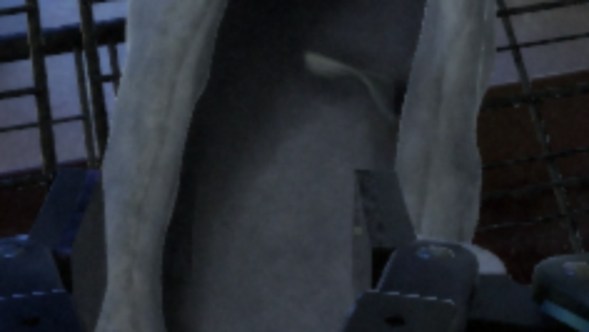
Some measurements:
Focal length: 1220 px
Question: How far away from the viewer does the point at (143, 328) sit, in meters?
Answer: 0.280m

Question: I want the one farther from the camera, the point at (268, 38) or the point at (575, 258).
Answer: the point at (268, 38)

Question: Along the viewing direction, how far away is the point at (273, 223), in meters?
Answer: 0.308m

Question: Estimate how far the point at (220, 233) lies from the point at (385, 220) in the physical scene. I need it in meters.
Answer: 0.127m

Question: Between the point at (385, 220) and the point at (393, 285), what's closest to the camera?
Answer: the point at (393, 285)

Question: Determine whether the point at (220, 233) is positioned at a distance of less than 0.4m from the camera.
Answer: yes

